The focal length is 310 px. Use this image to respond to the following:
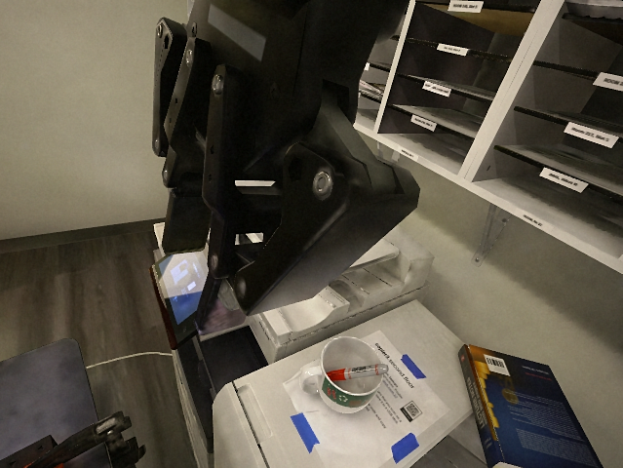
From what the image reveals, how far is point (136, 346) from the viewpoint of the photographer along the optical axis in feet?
5.487

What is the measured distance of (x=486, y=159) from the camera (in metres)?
0.545

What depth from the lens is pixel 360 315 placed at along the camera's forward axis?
0.776 metres

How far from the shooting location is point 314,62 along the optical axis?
0.071 metres

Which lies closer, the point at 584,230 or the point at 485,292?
the point at 584,230

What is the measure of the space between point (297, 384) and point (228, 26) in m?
0.629

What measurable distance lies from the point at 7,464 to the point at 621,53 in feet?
3.717

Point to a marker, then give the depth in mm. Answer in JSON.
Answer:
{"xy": [377, 368], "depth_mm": 559}

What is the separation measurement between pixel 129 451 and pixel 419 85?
2.852ft

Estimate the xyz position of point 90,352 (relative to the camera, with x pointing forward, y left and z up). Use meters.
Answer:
(1.602, 1.157, -0.618)

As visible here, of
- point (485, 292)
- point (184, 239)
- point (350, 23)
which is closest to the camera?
point (350, 23)

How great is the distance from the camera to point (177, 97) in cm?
11.1

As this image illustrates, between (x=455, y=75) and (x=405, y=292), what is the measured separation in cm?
57.0

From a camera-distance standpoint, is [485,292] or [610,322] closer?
[610,322]

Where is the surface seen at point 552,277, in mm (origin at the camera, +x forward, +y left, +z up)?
(749, -585, -106)

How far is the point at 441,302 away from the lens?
1.031 meters

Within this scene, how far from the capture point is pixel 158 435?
135.2 centimetres

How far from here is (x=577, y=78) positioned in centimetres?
55.6
